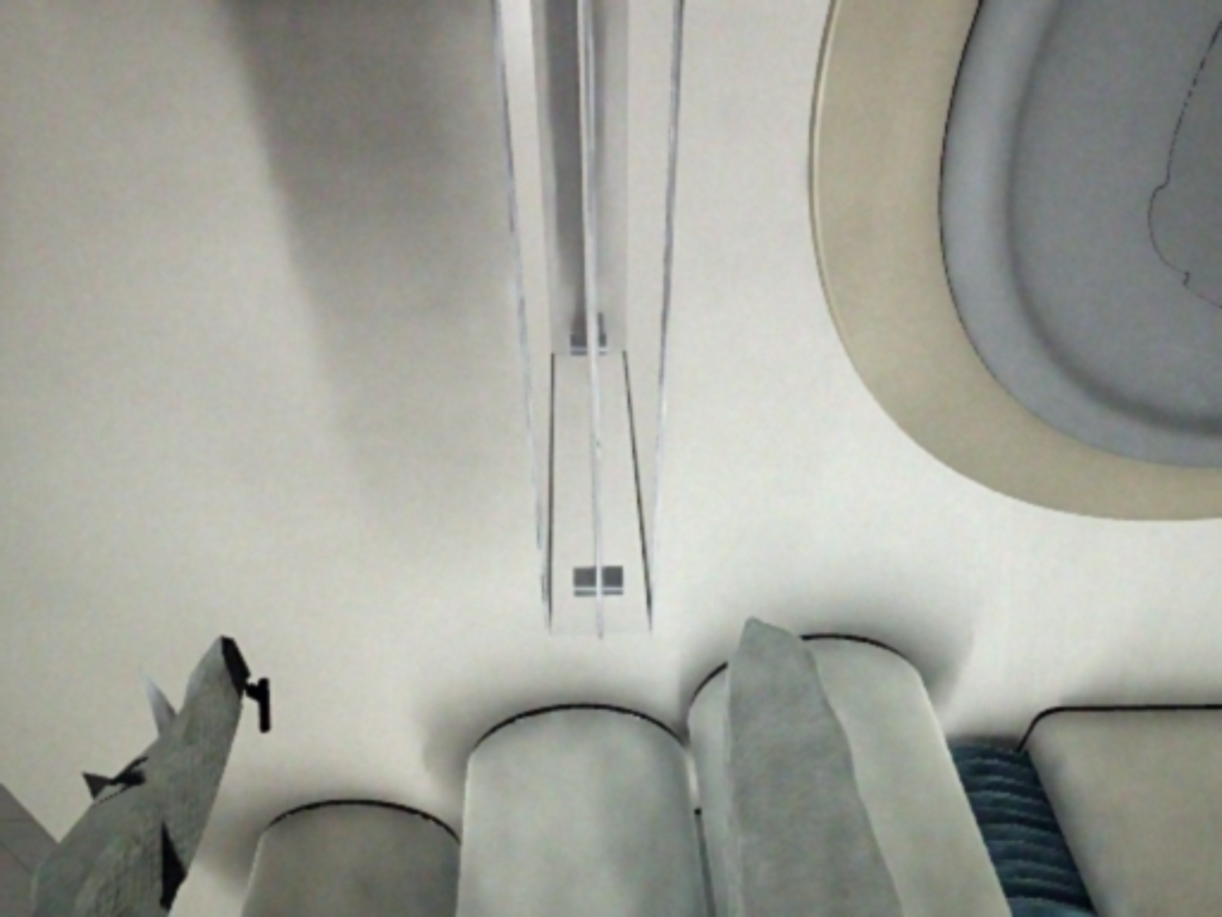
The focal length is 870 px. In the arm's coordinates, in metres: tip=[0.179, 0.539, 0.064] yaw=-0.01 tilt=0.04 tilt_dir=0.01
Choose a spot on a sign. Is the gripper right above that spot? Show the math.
Sign: pixel (585, 211)
Where the gripper would land: (515, 174)
Error right in the image ≈ 0.016 m
Error up in the image ≈ 0.038 m (as if seen from straight overhead; perspective puts the point's pixel below the landing spot)
Image right, in the arm's axes = (cos(yaw), sin(yaw)) = (cos(-0.01), sin(-0.01)) = (1.000, -0.010)
Image up, in the arm's axes = (-sin(yaw), cos(yaw)) = (0.010, 1.000)
Move = error right × image right + error up × image up = 0.016 × (1.000, -0.010) + 0.038 × (0.010, 1.000) = (0.016, 0.038) m
Target = tip + move = (0.179, 0.539) + (0.016, 0.038) = (0.195, 0.577) m
Length of the move = √(0.016² + 0.038²) = 0.041 m
Lined up (within 0.02 m)? 0.041 ≥ 0.02, so no
